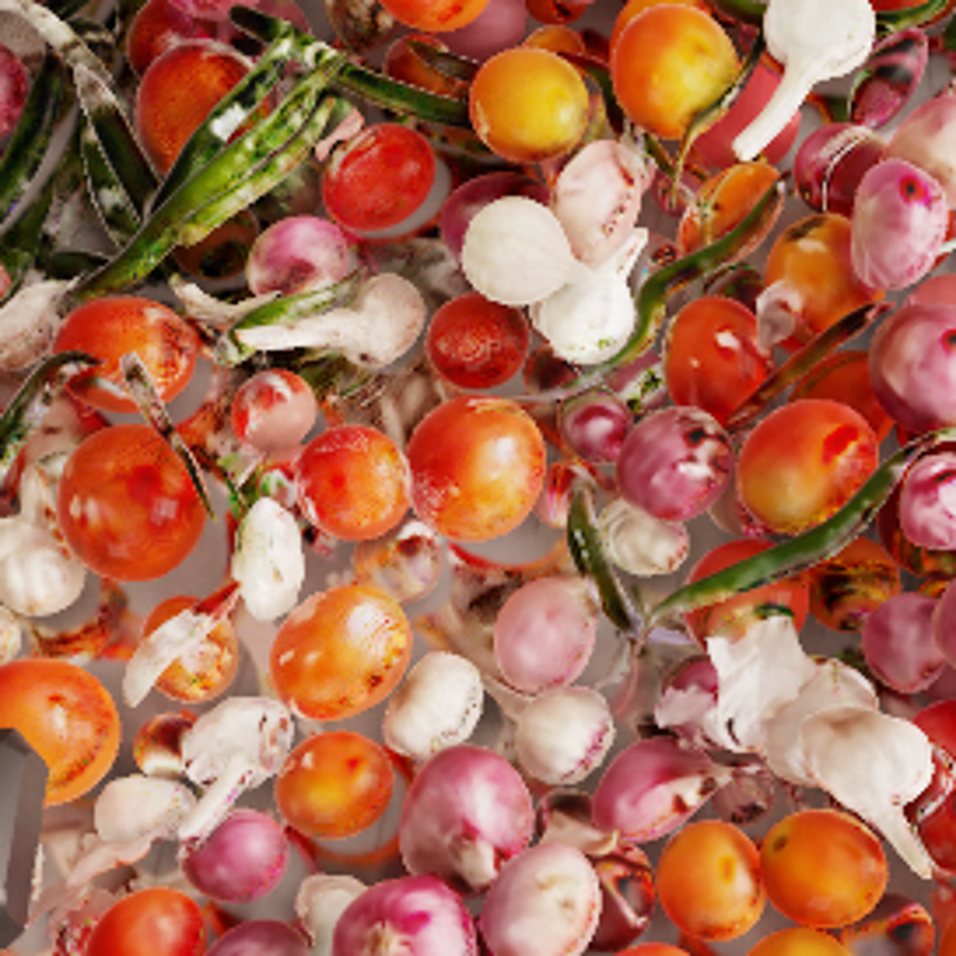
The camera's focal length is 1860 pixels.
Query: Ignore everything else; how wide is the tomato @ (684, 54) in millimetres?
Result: The span of the tomato @ (684, 54) from edge to edge is 40 mm.
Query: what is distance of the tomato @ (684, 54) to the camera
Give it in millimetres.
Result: The scene depth at the tomato @ (684, 54) is 646 mm.
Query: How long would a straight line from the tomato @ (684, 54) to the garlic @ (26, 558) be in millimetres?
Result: The tomato @ (684, 54) and the garlic @ (26, 558) are 291 mm apart.
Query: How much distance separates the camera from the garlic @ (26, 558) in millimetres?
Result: The z-distance from the camera to the garlic @ (26, 558) is 653 mm.
